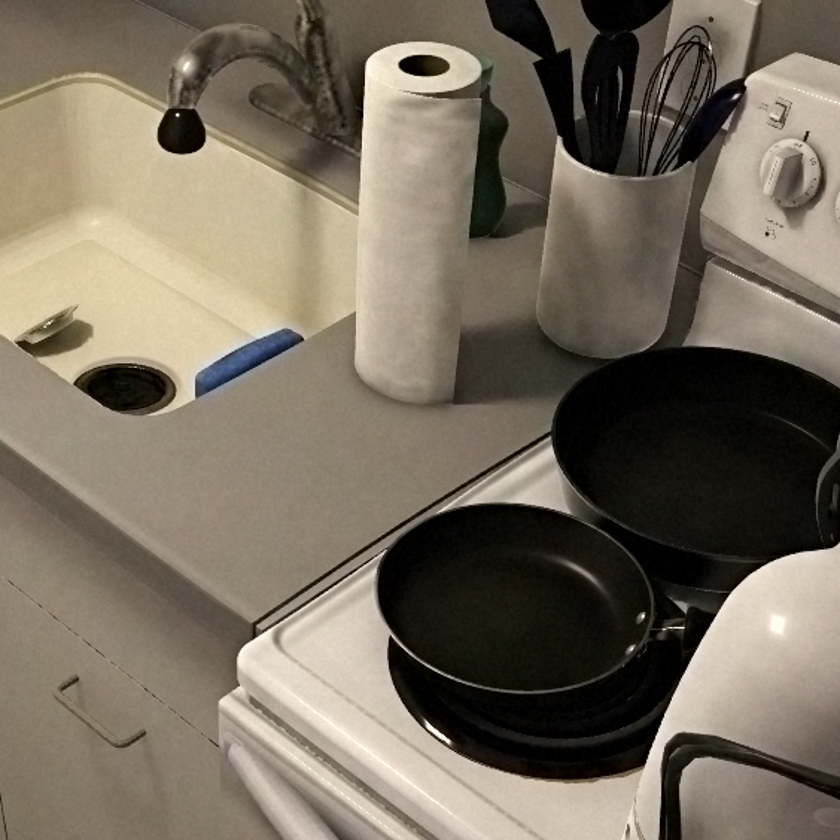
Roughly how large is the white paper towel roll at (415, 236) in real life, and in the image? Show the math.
Physical span ≈ 30.1 cm
Edges: (408, 401), (425, 41)
Apparent span = √((425 - 408)² + (401 - 41)²) = 360 px
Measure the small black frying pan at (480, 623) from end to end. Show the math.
Physical span ≈ 19.4 cm
Edges: (405, 530), (616, 671)
Apparent span = √((616 - 405)² + (671 - 530)²) = 254 px
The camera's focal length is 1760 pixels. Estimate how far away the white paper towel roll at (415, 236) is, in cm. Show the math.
Depth = focal length × physical span / apparent span = 1760 × 30.1 / 360 = 147.2 cm
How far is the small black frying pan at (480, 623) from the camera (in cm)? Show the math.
Depth = focal length × physical span / apparent span = 1760 × 19.4 / 254 = 134.4 cm
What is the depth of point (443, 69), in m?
1.387
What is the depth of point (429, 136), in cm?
135.3
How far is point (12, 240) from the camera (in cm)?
203.2
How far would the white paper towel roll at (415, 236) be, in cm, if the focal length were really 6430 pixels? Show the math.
Depth = focal length × physical span / apparent span = 6430 × 30.1 / 360 = 537.6 cm
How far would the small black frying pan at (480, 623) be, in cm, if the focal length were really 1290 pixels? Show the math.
Depth = focal length × physical span / apparent span = 1290 × 19.4 / 254 = 98.5 cm
